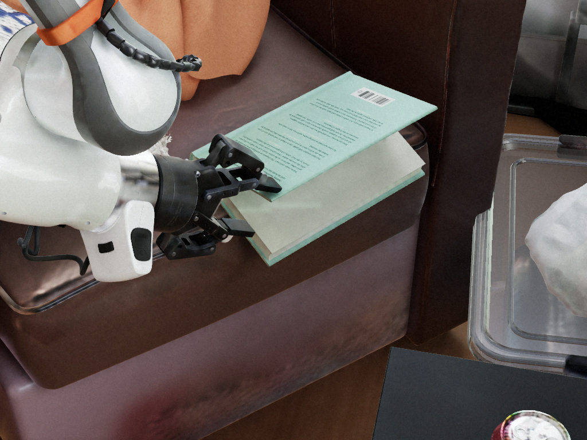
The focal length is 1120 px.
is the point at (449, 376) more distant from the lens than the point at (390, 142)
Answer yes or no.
no

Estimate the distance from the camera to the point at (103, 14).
approximately 85.2cm

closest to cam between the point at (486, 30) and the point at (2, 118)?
the point at (2, 118)

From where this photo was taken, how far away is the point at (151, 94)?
approximately 88.7cm

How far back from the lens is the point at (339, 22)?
approximately 148.8cm

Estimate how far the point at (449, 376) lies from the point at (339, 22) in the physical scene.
approximately 58.0cm

